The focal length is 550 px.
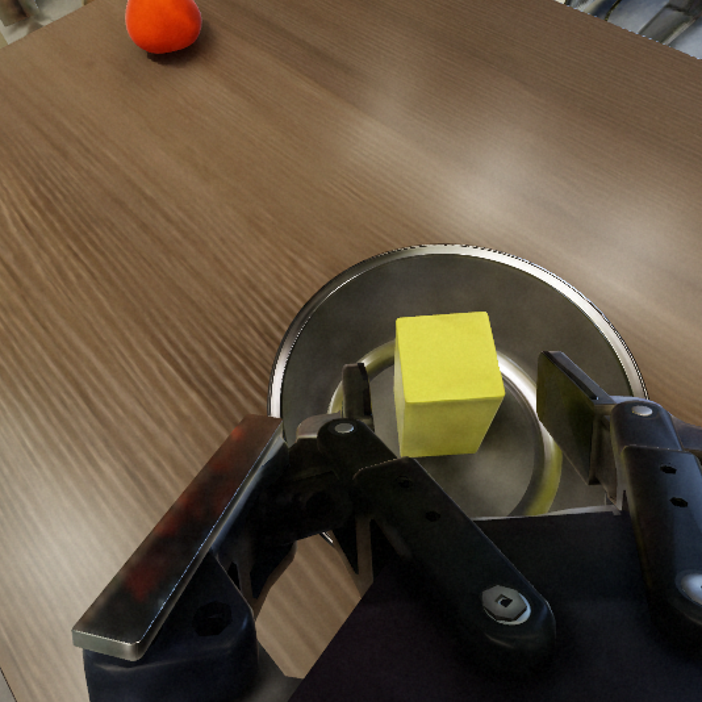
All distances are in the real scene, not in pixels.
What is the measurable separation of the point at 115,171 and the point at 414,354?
0.226m

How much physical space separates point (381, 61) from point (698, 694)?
34.5 cm

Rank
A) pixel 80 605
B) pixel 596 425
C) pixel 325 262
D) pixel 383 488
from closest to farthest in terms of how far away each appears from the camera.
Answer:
pixel 383 488, pixel 596 425, pixel 80 605, pixel 325 262

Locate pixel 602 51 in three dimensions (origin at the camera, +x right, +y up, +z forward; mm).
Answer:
(154, 183, 324)

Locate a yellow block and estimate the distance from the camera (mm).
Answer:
[427, 384], 167 mm

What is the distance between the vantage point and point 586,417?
0.138m

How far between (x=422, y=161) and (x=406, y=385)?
170 mm

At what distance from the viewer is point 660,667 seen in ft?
0.237

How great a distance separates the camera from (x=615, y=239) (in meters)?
0.262

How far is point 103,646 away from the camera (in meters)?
0.071

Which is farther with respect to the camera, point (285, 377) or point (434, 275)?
point (434, 275)

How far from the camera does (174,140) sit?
30.9 centimetres

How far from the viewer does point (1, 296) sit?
26.4 cm

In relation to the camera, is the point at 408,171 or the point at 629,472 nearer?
the point at 629,472

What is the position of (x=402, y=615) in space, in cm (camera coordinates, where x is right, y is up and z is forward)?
(0.7, -3.6, 8.1)

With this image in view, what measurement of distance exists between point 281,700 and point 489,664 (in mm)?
28

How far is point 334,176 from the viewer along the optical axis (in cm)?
28.9

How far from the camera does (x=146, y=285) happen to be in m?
0.263
